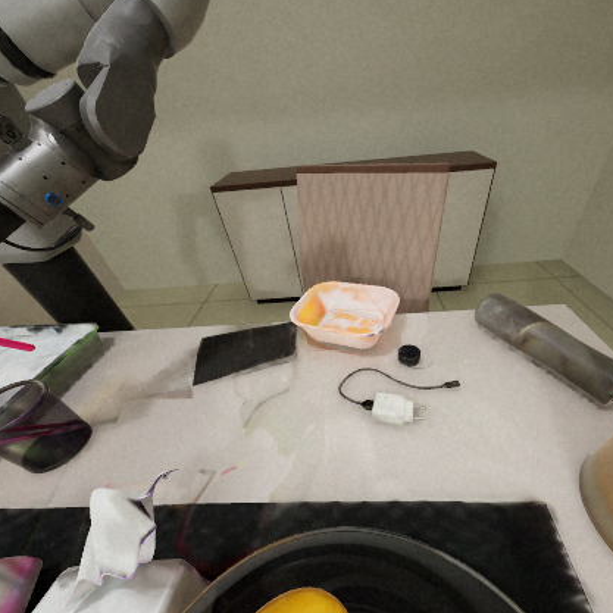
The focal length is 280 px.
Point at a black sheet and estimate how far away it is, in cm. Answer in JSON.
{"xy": [262, 346], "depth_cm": 54.1}
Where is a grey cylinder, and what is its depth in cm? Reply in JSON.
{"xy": [538, 346], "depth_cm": 43.9}
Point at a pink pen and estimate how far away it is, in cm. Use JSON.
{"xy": [2, 341], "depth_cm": 32.7}
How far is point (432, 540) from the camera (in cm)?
29.6
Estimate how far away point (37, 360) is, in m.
0.524
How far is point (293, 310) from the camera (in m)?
0.532
